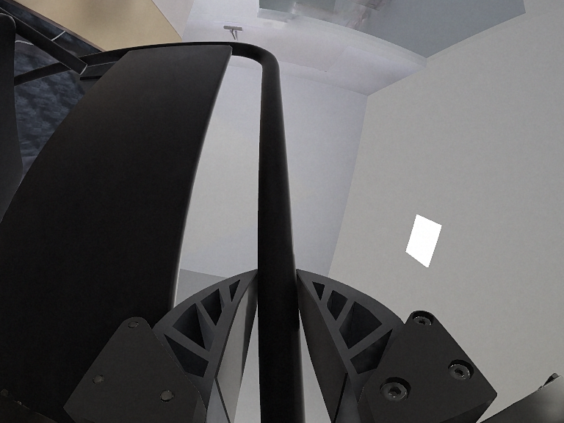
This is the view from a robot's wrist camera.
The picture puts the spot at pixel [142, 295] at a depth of 3.5 in.
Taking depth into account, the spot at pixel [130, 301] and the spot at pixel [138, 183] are 2.4 in apart.
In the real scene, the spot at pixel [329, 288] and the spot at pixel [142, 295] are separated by 2.9 in, point to point.
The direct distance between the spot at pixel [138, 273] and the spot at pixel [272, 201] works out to 2.7 in.
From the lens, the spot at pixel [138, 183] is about 4.7 in away.
